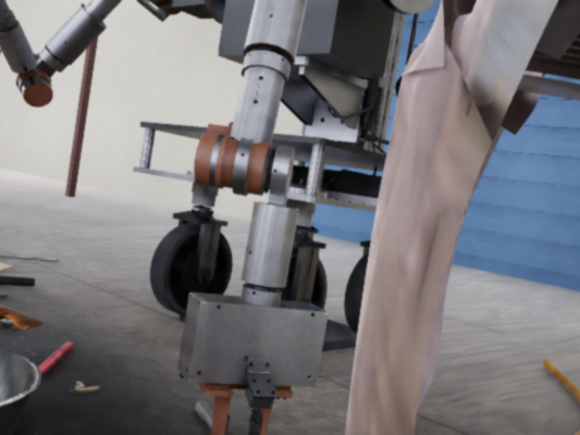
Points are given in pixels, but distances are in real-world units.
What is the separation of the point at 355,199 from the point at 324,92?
213mm

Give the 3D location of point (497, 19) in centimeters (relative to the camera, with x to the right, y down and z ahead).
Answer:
(13.0, -12.4, 40.7)

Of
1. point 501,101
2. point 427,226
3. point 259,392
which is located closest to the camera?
point 501,101

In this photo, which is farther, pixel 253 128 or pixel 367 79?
pixel 367 79

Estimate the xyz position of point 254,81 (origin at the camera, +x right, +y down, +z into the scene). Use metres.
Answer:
(-0.038, -0.145, 0.686)

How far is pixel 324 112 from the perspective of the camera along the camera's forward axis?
1395 millimetres

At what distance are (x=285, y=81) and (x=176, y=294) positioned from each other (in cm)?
69.5

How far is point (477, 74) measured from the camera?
414 mm

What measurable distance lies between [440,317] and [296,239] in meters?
0.29

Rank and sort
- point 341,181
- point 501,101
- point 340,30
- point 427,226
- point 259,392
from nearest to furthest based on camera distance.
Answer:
1. point 501,101
2. point 427,226
3. point 259,392
4. point 340,30
5. point 341,181

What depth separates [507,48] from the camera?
0.40 meters

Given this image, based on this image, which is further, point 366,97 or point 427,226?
point 366,97

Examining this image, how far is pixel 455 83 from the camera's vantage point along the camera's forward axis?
1.412 feet

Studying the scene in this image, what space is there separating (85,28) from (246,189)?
3.159ft

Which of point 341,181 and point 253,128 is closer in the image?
point 253,128

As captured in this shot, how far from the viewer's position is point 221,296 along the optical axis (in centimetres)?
68.0

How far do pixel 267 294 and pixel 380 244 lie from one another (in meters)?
0.20

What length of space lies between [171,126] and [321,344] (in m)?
0.66

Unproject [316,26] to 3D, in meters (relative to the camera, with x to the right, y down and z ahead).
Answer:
(0.046, -0.336, 1.138)

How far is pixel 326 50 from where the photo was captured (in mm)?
1119

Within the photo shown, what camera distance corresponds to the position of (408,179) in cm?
46.9

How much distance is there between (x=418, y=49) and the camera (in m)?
0.51

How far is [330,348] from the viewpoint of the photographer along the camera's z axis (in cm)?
126.2
